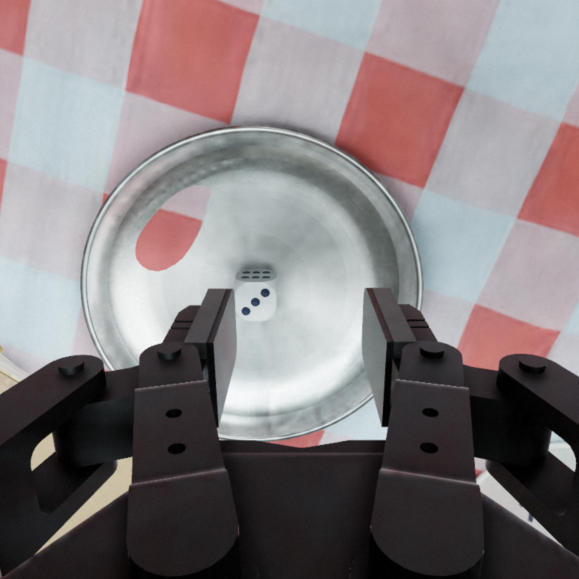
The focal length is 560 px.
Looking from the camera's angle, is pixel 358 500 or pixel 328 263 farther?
pixel 328 263

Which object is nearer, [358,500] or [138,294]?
[358,500]

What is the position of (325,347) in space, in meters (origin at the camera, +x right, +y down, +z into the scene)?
(0.016, 0.026, 0.250)

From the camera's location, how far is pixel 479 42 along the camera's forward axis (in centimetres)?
20.6

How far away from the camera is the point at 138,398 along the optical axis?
0.297ft

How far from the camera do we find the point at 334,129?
21.8 cm

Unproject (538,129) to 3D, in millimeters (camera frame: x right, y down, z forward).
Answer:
(97, -63, 219)

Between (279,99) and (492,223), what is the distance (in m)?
0.101

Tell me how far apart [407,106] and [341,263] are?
6.7cm

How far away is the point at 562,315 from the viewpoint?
243 millimetres

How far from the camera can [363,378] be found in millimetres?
247

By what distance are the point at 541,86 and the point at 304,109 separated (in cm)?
9.1

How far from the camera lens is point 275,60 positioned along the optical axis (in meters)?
0.207

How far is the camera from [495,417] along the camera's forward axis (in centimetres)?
10.9

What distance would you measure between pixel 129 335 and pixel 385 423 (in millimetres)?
145

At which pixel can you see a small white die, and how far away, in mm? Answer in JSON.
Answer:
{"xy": [261, 299], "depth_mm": 222}

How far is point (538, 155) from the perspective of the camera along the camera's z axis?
222mm

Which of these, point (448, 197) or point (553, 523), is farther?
point (448, 197)
